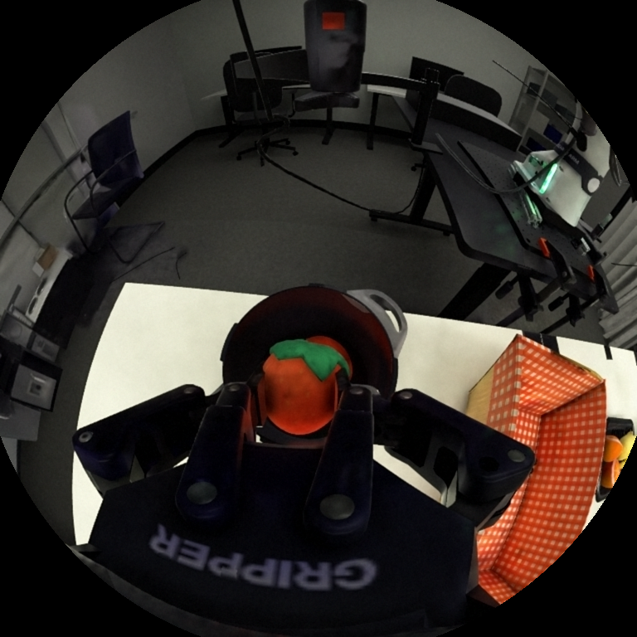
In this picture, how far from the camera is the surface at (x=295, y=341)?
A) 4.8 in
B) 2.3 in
A
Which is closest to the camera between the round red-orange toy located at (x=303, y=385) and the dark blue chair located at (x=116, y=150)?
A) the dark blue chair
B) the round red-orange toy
B
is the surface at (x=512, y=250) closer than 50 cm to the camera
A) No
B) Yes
B
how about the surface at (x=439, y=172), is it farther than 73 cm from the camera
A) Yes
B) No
B
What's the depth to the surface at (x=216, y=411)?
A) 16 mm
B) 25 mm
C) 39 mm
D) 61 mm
D
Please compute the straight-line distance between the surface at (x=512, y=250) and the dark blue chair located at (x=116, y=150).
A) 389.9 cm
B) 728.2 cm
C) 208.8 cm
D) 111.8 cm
C
